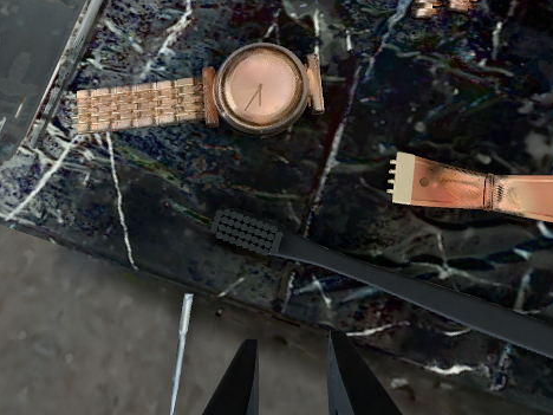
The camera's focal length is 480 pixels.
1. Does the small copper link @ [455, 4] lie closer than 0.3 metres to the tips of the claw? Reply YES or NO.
YES
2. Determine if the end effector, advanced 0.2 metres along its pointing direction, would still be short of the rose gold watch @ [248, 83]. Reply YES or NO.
NO
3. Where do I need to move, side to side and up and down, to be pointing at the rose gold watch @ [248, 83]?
Left: 0.017 metres, up: 0.026 metres
